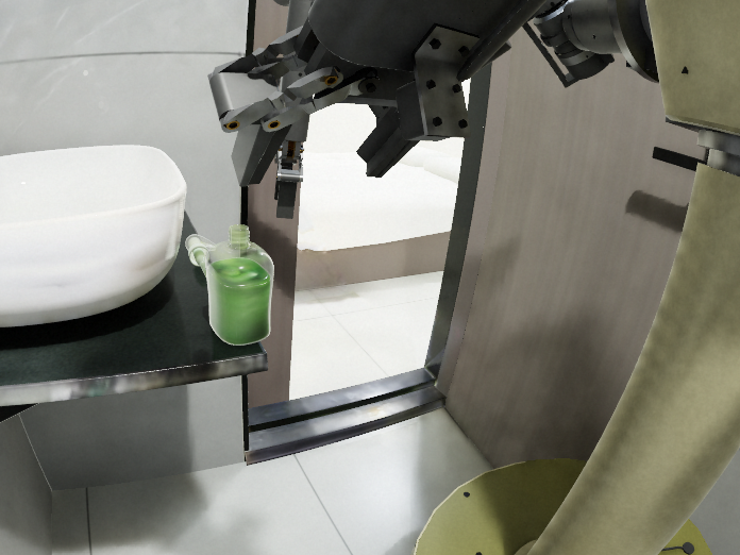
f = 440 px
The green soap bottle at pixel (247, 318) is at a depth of 38.7cm.
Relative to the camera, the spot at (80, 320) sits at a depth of 38.8cm.
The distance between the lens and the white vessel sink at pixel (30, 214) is 54.0cm.
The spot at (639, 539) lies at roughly 36.8cm from the camera.
